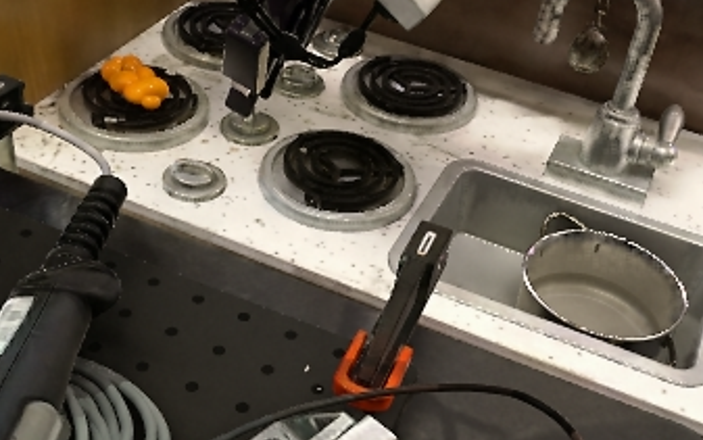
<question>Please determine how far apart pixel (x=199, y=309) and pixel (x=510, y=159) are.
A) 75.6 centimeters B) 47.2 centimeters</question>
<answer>B)</answer>
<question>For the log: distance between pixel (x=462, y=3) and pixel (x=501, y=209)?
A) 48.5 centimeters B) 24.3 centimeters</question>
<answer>B)</answer>
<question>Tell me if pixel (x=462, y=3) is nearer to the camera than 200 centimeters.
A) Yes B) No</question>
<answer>A)</answer>
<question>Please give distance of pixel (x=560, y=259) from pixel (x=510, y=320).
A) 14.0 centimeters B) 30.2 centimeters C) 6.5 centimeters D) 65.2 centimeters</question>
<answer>A)</answer>
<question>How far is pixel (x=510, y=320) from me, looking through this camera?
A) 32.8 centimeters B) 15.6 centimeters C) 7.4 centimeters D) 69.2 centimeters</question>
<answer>D)</answer>
